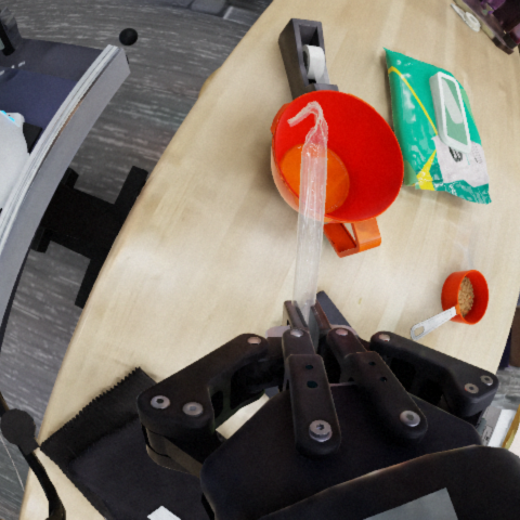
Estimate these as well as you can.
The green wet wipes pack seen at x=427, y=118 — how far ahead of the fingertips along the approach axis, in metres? About 0.218 metres.
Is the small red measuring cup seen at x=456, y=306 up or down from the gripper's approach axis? Down.
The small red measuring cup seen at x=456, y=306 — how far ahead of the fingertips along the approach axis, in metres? About 0.137 metres.
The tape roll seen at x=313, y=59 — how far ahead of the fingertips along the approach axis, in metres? About 0.190 metres.
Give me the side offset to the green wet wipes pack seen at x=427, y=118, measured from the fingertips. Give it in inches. 8.6 inches right.
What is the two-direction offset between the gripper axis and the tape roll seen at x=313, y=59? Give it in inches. 1.9 inches right, 8.7 inches up.
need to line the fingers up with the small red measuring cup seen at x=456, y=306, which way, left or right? Right.
